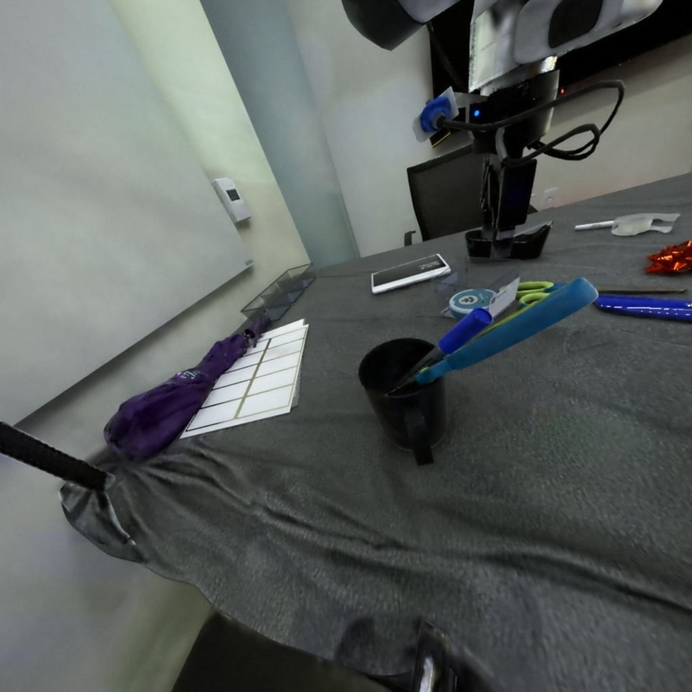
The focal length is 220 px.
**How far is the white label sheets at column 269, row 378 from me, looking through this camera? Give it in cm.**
about 45.1 cm

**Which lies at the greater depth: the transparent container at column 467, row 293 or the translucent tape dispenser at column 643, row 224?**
the translucent tape dispenser

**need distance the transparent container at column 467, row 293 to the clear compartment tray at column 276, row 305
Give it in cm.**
about 50.8 cm

